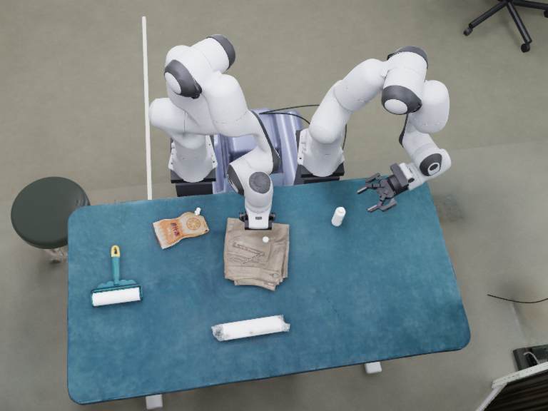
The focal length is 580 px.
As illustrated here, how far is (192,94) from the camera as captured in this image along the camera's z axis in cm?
159.7

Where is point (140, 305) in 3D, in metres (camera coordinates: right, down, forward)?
(-0.460, 0.346, 2.000)

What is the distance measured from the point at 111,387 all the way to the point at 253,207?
745 millimetres

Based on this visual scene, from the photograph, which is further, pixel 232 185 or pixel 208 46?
pixel 232 185

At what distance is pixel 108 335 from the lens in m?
1.948

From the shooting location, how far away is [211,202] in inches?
86.24

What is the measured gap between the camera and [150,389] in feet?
6.179

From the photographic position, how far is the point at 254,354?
6.414ft

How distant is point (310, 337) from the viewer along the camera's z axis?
6.536 ft

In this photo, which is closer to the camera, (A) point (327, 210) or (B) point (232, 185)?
(B) point (232, 185)

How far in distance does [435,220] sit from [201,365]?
3.373 ft

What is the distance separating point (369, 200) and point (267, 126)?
50.4cm

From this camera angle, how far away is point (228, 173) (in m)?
1.840

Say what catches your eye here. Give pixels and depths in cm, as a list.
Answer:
- round stool (39, 198): 238.9 cm
- folded brown trousers (262, 269): 206.1 cm
- orange pouch (166, 230): 210.5 cm
- white roll (220, 330): 194.7 cm

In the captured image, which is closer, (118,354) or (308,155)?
(118,354)

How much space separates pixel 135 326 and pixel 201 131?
2.287ft

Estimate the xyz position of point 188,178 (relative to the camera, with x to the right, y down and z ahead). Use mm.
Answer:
(-325, -101, 2186)

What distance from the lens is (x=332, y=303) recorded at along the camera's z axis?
6.728 ft
